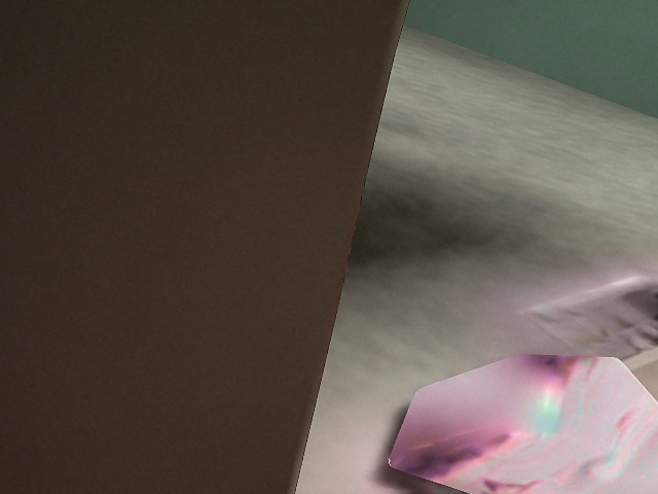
What's the camera depth reading for pixel (x=393, y=375), in cm? Just the number.
88.0
Pixel (x=343, y=340) further away than pixel (x=437, y=483)? (yes/no)
Yes.
Which is at a greater distance from the camera, pixel (x=321, y=446) or pixel (x=276, y=175)?
pixel (x=321, y=446)
How far apart, point to point, are pixel (x=393, y=375) and pixel (x=276, y=175), in cm? Just the number.
79.5
Checking: how far is pixel (x=111, y=307) from pixel (x=367, y=391), in cm? Just the number.
75.8
